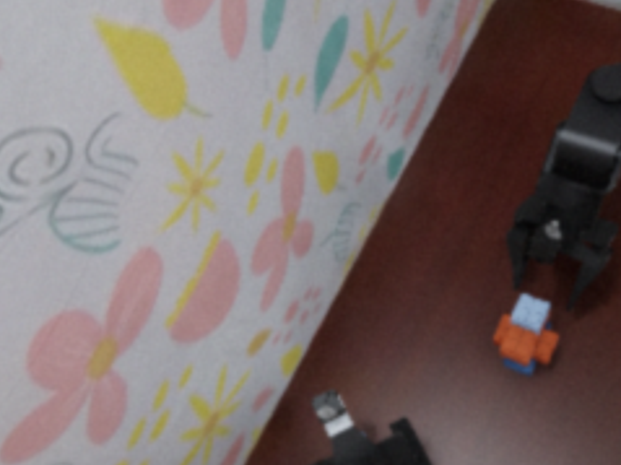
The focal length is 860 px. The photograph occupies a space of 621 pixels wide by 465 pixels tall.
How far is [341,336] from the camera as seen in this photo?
1.025 m

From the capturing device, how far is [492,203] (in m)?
1.049

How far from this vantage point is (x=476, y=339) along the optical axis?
3.222 feet

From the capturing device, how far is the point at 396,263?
1.047m

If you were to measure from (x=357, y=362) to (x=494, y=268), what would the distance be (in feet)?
0.652

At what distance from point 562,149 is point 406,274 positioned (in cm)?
26.8

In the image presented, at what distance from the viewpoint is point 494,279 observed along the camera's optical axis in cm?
100.7

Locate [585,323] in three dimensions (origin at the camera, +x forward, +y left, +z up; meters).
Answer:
(0.958, -0.315, -0.104)

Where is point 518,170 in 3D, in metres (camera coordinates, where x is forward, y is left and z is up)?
(1.059, -0.262, 0.078)

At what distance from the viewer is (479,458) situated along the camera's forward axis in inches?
36.43

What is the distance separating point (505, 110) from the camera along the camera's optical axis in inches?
43.30

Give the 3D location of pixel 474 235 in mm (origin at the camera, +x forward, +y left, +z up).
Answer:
(1037, -202, -3)

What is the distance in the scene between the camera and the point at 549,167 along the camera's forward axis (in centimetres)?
86.5

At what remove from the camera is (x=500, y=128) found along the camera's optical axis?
109.0cm
